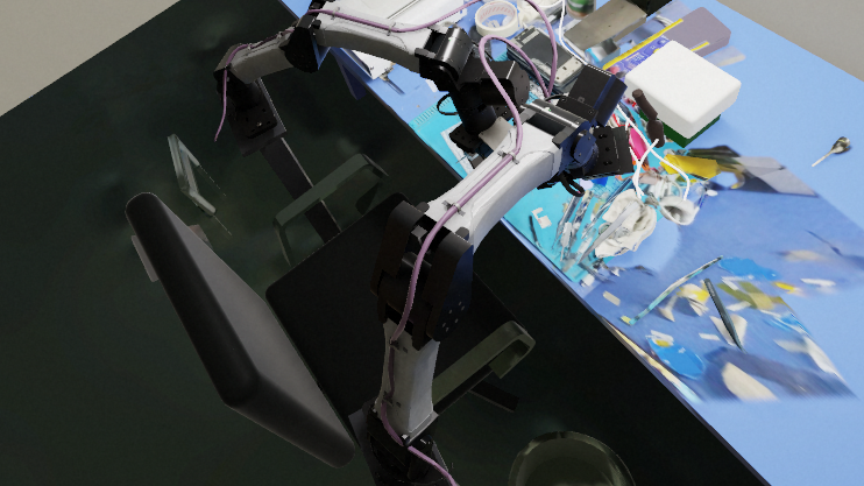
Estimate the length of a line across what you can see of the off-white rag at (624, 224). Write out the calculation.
Physical size ≈ 12.0 cm
Edges: (597, 256), (643, 203)
Apparent size = sqrt((643 - 597)^2 + (256 - 203)^2) = 70 px
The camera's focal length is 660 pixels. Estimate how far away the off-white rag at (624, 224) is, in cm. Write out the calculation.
Depth = focal length * physical size / apparent size = 660 * 12.0 / 70 = 113.1 cm
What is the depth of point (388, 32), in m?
1.020
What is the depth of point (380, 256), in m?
0.701
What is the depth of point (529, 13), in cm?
138.2
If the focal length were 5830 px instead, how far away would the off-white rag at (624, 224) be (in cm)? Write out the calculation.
Depth = focal length * physical size / apparent size = 5830 * 12.0 / 70 = 999.4 cm
